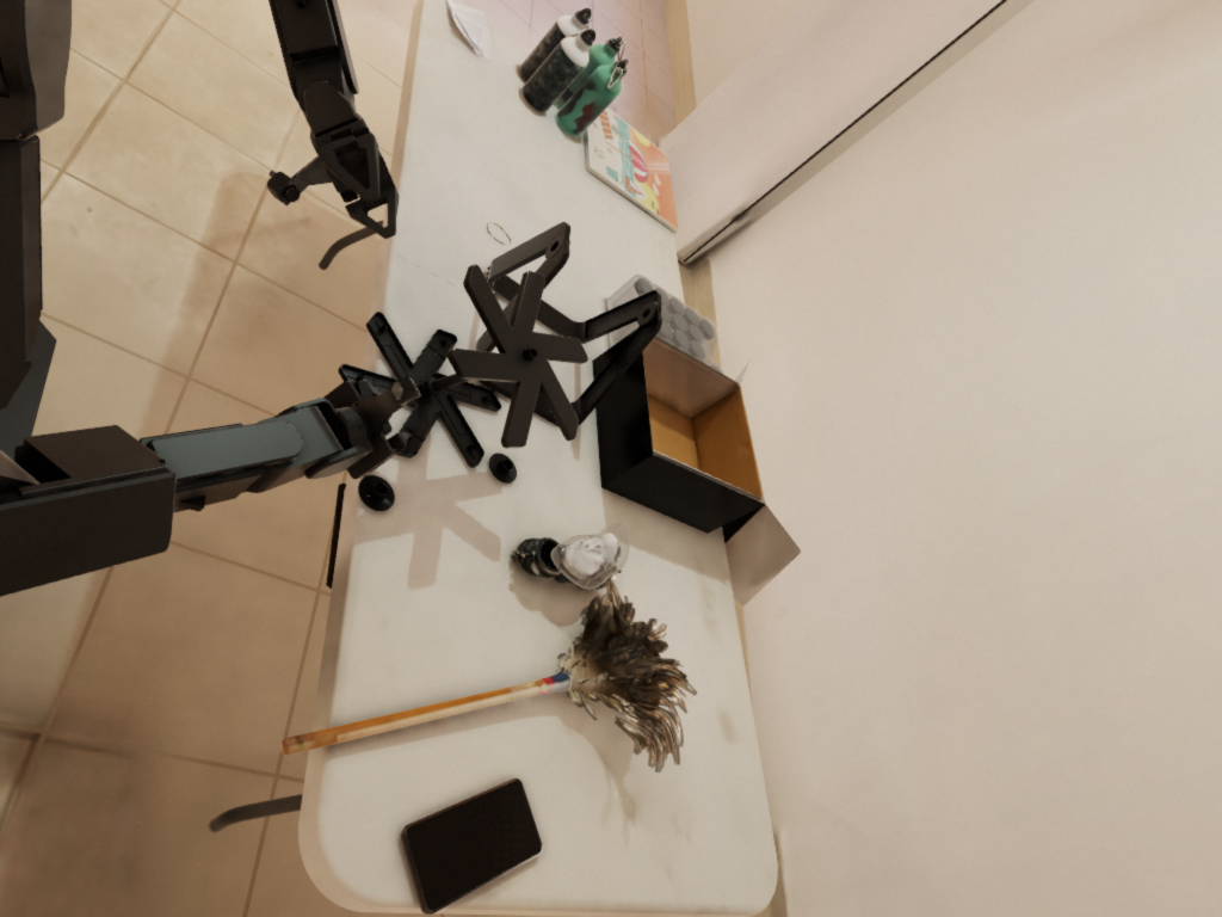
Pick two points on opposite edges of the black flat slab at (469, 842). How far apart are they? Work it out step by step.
Real size ≈ 9.2 cm
Edge pixels: (453, 803), (487, 883)
Size in pixels = √((487 − 453)² + (883 − 803)²) = 87 px
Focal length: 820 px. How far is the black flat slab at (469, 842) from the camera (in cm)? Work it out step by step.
Distance from the camera = focal length × real size ÷ size in pixels = 820 × 9.2 ÷ 87 = 86.7 cm
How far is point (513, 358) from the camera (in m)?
1.048
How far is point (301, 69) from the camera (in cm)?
102.5
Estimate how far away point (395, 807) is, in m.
0.875
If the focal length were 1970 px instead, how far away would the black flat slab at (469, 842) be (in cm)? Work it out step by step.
Distance from the camera = focal length × real size ÷ size in pixels = 1970 × 9.2 ÷ 87 = 208.3 cm
